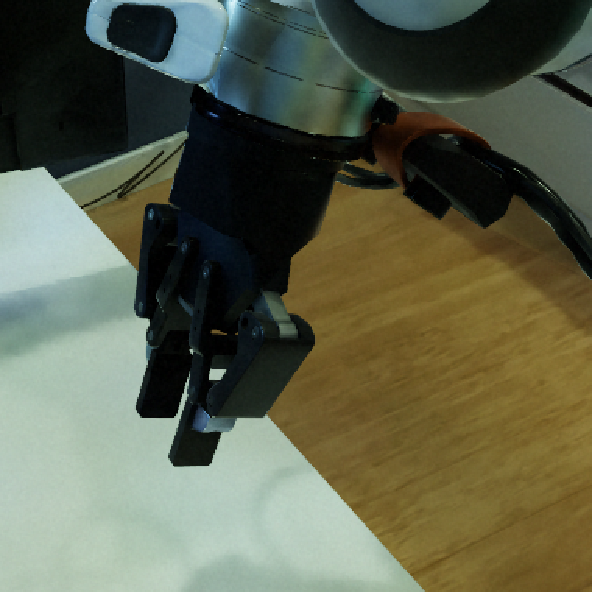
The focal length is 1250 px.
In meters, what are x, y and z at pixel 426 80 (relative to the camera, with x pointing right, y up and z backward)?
(0.042, 0.070, -0.412)

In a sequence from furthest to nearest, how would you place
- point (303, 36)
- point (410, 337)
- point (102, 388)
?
point (410, 337)
point (102, 388)
point (303, 36)

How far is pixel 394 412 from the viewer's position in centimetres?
193.7

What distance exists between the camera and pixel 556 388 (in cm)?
199.7

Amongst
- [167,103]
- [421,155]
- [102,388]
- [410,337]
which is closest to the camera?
[421,155]

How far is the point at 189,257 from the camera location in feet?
1.936

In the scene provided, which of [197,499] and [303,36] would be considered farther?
[197,499]

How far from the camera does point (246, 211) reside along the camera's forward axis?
545 mm

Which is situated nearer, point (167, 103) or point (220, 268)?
point (220, 268)

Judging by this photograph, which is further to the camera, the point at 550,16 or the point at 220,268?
the point at 220,268

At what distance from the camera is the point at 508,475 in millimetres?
1838

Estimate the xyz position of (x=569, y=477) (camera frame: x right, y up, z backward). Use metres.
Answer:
(0.401, -0.266, -1.841)

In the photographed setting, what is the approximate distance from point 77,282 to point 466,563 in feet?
3.038

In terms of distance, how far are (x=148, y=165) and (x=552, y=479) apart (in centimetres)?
98.3

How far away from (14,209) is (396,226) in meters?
1.375

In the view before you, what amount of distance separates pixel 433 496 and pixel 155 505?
1073 mm

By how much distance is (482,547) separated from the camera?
172.6 centimetres

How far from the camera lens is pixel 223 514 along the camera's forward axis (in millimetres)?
774

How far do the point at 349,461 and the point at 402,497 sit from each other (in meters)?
0.101

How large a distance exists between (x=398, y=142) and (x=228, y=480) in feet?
1.027

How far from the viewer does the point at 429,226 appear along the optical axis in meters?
2.344

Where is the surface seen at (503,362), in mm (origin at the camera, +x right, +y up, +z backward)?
(337, -108, -2043)

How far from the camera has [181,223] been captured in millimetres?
611
